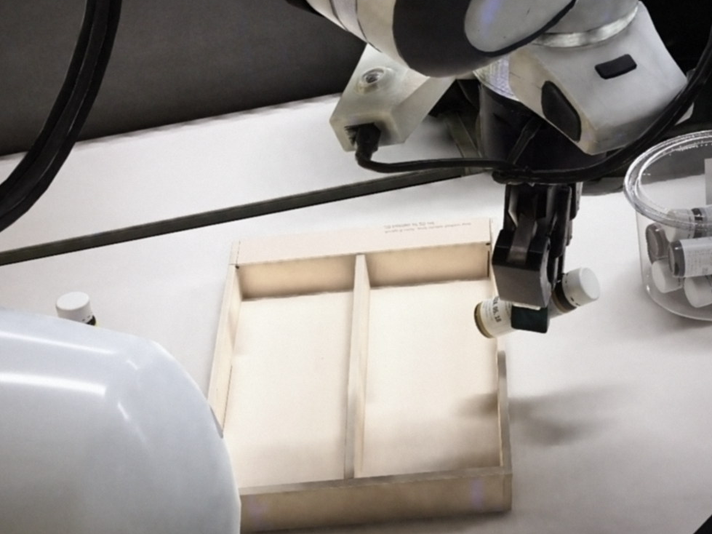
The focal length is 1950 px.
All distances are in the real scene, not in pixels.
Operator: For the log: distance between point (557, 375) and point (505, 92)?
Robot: Around 0.26 m.
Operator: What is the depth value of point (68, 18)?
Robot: Around 1.51 m.
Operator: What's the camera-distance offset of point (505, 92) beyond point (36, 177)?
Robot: Around 0.49 m.
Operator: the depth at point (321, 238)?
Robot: Around 1.32 m.
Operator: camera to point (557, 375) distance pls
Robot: Around 1.20 m.
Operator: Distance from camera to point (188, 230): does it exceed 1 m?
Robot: Yes.
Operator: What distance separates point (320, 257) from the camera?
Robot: Around 1.30 m.
